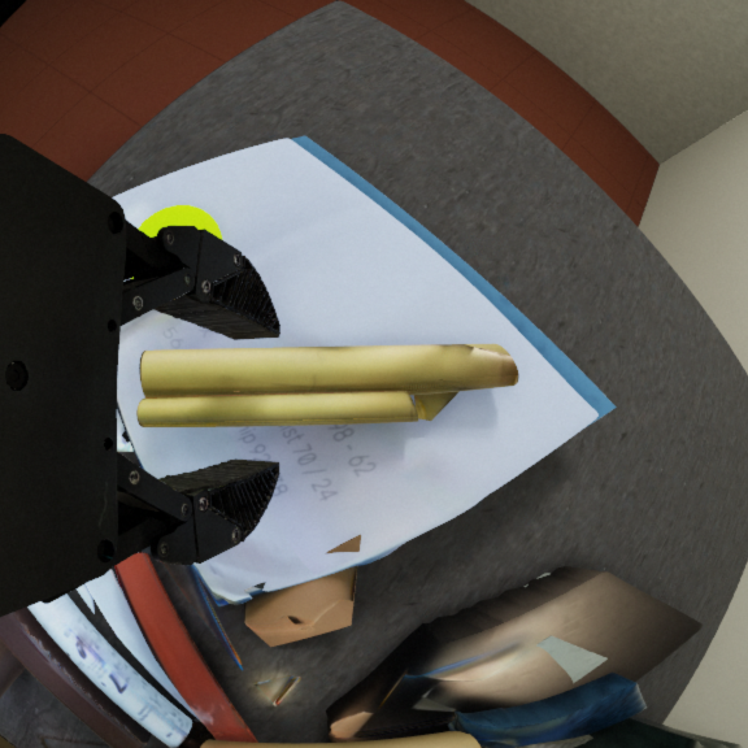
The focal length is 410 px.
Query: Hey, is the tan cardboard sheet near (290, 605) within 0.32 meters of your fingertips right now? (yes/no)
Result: yes
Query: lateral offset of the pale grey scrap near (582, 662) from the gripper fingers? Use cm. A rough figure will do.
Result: right: 22 centimeters
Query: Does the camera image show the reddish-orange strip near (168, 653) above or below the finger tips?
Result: below
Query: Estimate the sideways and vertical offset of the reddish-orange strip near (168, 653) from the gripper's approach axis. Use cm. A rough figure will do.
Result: left: 11 centimeters and down: 20 centimeters
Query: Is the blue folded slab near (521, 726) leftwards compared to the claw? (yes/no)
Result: no
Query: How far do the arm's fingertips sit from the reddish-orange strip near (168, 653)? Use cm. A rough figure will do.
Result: roughly 23 centimeters
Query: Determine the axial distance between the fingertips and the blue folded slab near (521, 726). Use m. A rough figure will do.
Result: roughly 0.09 meters
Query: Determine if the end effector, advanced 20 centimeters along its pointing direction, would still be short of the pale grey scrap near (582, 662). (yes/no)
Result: no
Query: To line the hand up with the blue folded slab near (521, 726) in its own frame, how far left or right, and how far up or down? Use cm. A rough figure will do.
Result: right: 16 centimeters and down: 27 centimeters
